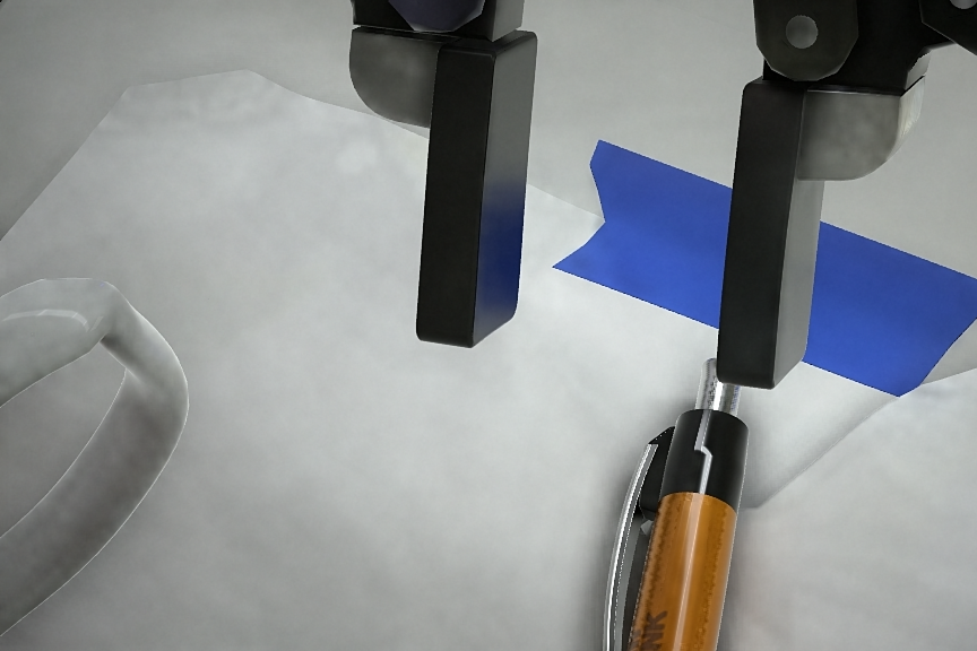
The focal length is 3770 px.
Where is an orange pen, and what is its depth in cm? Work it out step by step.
Location: (702, 536)
Edges: (643, 568), (727, 582)
Size in the image = √((727 - 643)² + (582 - 568)²) = 85 px
True size ≈ 1.2 cm
Distance from the camera = focal length × true size / size in the image = 3770 × 1.2 / 85 = 53.2 cm
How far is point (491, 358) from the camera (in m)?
0.56
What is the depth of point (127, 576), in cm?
54.5
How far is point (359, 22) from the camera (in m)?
0.46
